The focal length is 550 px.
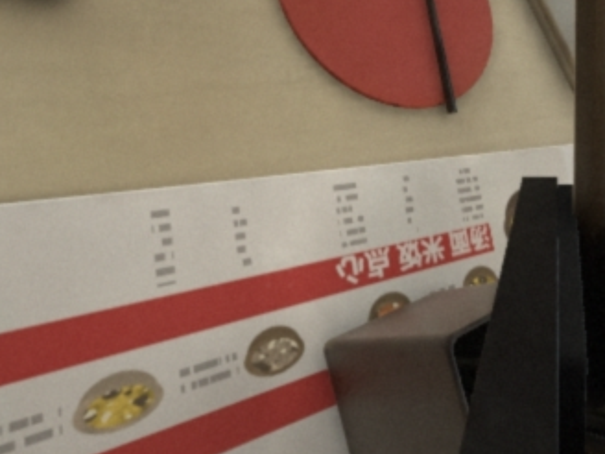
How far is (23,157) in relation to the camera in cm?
32.4

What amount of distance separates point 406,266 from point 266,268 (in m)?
0.085

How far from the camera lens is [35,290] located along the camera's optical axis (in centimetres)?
31.8

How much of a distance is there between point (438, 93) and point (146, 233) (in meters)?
0.194

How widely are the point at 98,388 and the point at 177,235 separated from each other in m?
0.070

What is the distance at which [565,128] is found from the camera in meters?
0.447

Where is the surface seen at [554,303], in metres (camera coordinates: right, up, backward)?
(0.028, -0.010, -0.062)

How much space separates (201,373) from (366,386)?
0.079 m

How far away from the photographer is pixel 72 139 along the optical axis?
1.085 feet

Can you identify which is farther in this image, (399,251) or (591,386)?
(399,251)

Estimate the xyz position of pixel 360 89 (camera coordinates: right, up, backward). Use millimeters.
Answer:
(38, 89, -377)

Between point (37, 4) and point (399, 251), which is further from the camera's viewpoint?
point (399, 251)

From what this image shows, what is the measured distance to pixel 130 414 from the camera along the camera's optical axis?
1.065ft

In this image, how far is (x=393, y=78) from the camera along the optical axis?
0.386 m

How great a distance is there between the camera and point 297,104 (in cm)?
36.8

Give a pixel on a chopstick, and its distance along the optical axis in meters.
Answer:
(604, 6), 0.069 meters

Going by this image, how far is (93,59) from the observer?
13.26 inches
